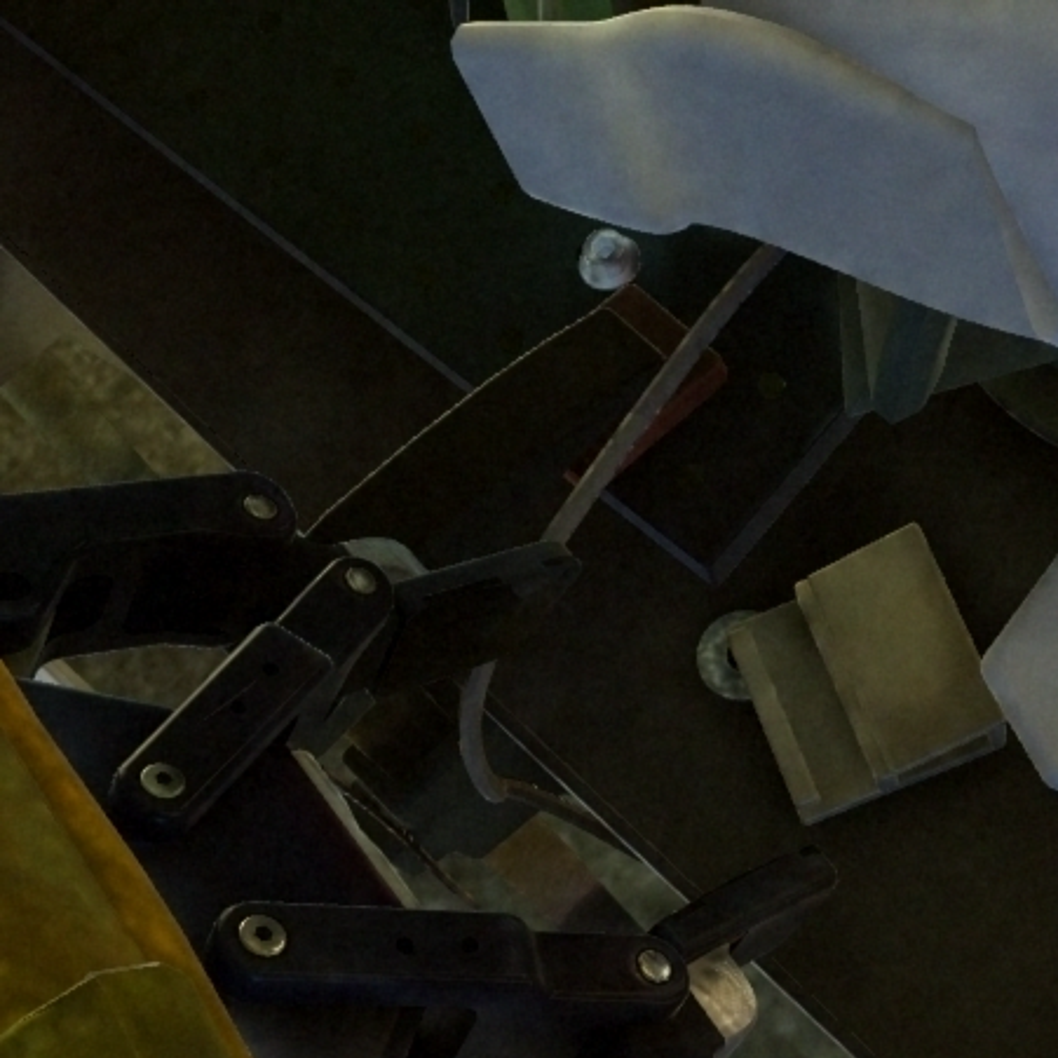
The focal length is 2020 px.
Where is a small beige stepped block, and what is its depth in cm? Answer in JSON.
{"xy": [866, 707], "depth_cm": 38.2}
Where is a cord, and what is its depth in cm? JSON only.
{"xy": [704, 329], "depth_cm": 38.5}
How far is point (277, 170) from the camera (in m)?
0.459
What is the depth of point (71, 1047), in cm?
13.1
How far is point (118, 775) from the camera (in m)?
0.254
